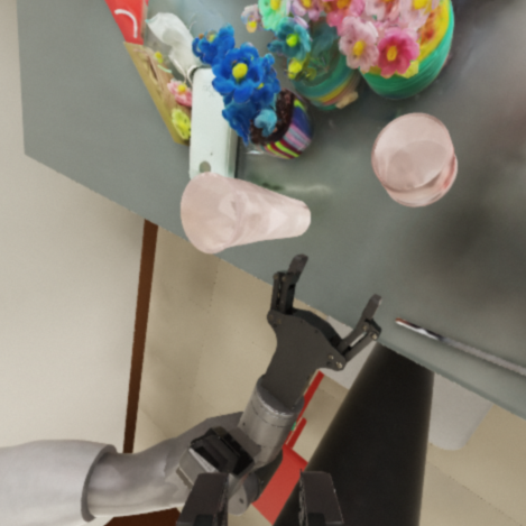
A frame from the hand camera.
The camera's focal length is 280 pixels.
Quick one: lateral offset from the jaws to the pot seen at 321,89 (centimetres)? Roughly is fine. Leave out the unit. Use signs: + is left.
-4

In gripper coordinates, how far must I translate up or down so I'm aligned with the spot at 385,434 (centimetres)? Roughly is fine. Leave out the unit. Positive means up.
-13

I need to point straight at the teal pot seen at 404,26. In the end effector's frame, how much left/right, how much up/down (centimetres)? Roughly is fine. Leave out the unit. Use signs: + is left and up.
-10, 25

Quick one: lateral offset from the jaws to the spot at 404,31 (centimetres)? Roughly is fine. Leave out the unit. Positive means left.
-9

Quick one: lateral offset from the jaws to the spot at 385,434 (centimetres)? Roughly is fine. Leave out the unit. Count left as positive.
-13

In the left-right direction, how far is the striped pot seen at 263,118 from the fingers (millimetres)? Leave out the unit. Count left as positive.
13

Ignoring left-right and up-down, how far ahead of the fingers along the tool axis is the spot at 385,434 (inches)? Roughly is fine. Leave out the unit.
10

